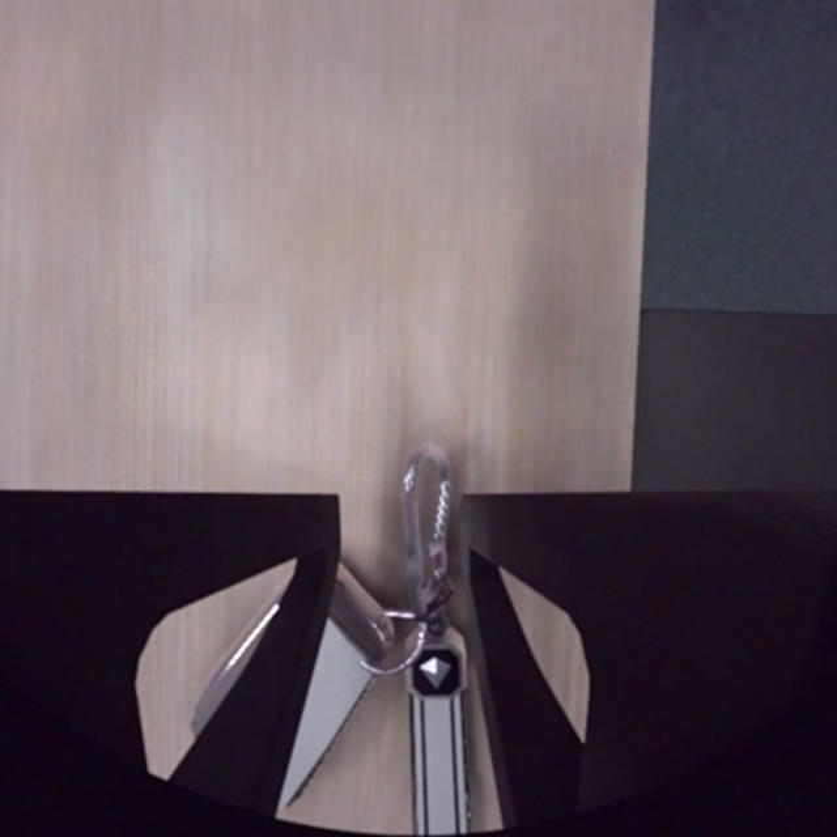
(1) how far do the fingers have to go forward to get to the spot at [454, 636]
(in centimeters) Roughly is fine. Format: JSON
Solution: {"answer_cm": 2}
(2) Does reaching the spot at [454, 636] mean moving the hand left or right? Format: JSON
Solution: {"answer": "right"}
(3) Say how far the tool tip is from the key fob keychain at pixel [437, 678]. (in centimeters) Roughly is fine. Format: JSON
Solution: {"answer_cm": 6}
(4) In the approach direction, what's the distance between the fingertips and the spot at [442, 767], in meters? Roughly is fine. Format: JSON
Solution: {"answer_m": 0.01}
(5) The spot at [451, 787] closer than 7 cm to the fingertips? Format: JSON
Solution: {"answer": false}
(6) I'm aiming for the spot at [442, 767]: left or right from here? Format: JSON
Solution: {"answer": "right"}
